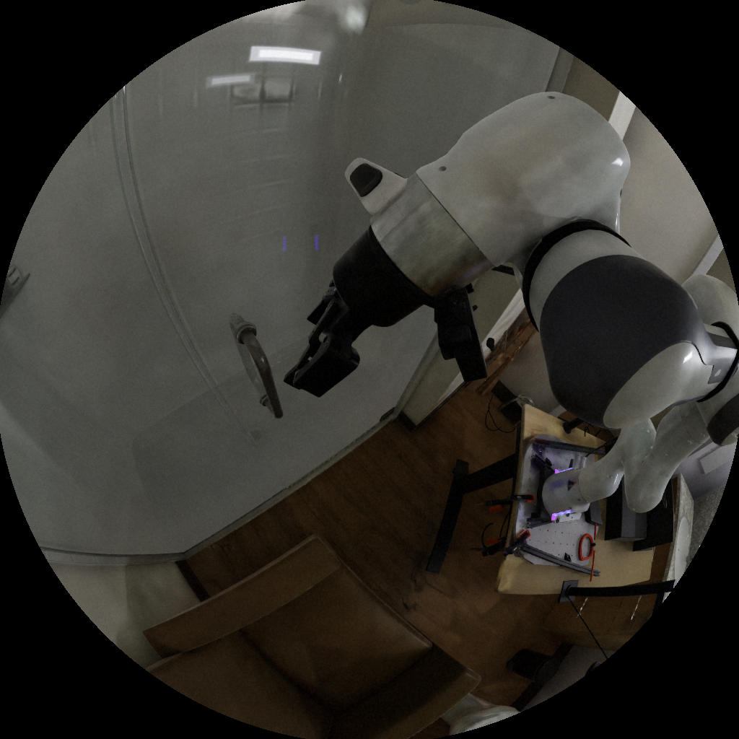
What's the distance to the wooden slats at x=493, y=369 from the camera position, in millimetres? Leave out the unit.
1610
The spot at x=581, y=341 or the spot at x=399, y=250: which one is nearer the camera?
spot at x=581, y=341
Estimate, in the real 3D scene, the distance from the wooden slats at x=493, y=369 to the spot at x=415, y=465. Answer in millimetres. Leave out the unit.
818
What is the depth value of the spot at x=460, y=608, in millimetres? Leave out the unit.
950
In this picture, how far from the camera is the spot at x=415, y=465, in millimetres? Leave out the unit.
1448
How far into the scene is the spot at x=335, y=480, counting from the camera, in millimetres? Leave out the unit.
1320
